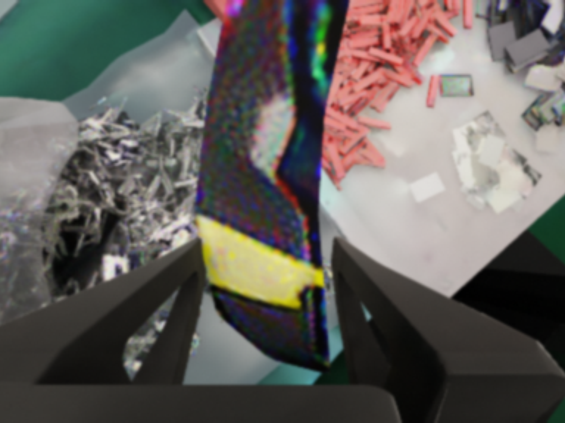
Query: Is the off-white thin chips at <518, 184> more in the foreground than the spot at pixel <203, 194>?
Result: no
Query: what depth is the spot at pixel <168, 254> at
Answer in cm. Reply in plain English.
Result: Roughly 9.4 cm.
Query: Depth to the white shallow tray at <439, 250>, please. Answer in cm. Reply in plain English.
Result: It's 24.6 cm away.
Query: How far into the scene is the spot at pixel <427, 147>, counting from the camera? Answer in cm. Reply in plain English.
Result: Close to 25.6 cm.
Query: How far would I have to move to get from the off-white thin chips at <518, 184> to the white shallow tray at <439, 250> in a straight line? Answer in cm. Reply in plain English.
Result: 9.2 cm or so.
